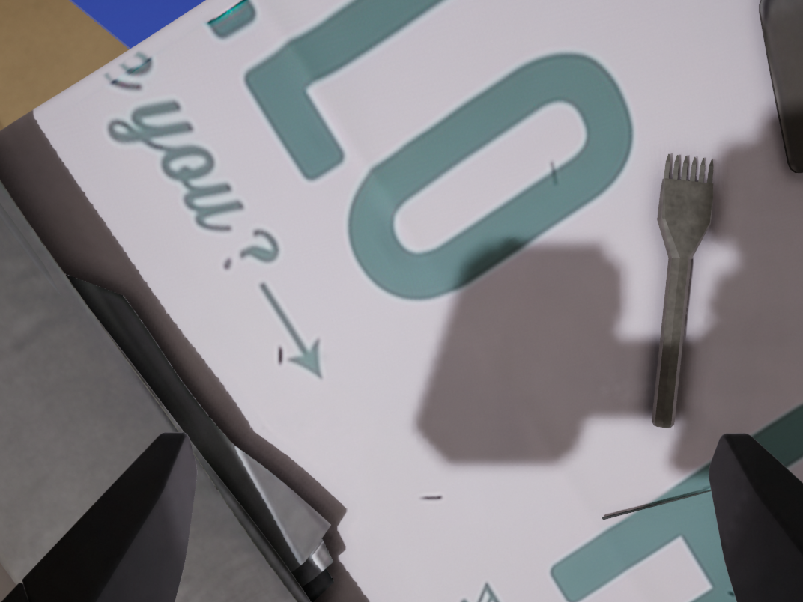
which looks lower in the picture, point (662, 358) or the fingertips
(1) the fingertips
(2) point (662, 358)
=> 1
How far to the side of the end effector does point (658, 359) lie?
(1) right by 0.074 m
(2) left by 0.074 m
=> 1
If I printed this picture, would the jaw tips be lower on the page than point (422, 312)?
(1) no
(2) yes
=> 2
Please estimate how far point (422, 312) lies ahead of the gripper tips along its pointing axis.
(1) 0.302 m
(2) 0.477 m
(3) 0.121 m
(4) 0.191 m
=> 3
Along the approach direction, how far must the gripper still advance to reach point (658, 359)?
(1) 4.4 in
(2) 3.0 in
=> 1
